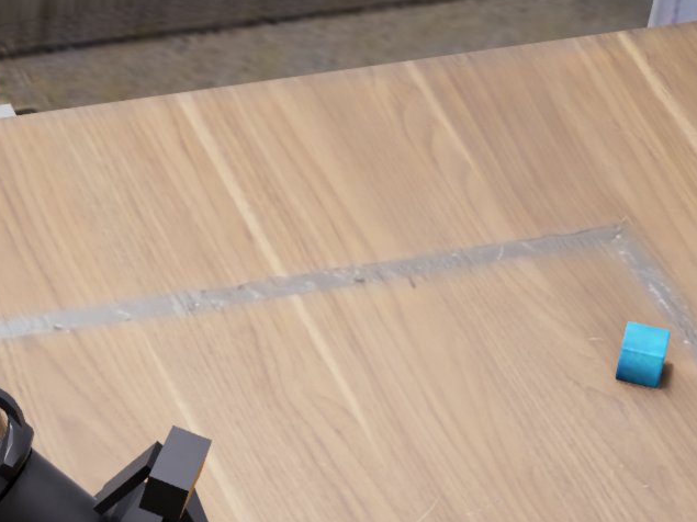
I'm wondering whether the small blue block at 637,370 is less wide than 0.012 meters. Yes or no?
no
